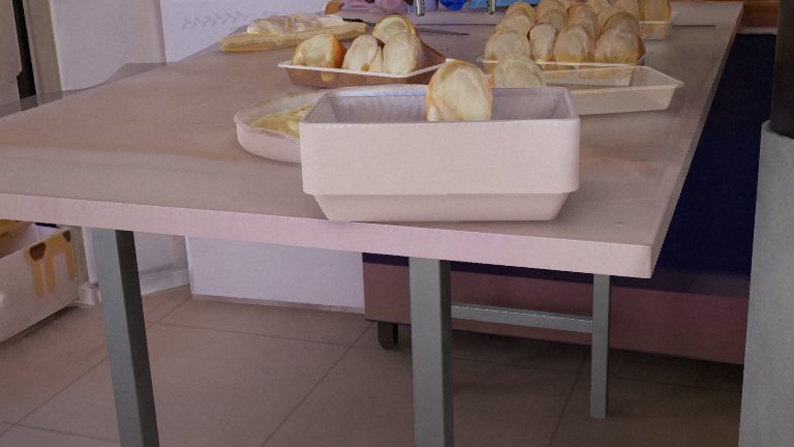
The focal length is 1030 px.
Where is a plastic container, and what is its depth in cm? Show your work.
Position in the image: (387, 174)
Edges: (300, 156), (578, 153)
Size in the image = sqrt((578 - 300)**2 + (156 - 153)**2) = 278 px
Physical size ~ 20.6 cm
Depth = focal length * physical size / size in the image = 1030 * 20.6 / 278 = 76.3 cm
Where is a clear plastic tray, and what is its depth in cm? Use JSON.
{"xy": [598, 84], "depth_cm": 123.0}
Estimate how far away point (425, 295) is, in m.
1.060
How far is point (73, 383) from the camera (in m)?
2.568
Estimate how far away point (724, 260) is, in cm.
227.4
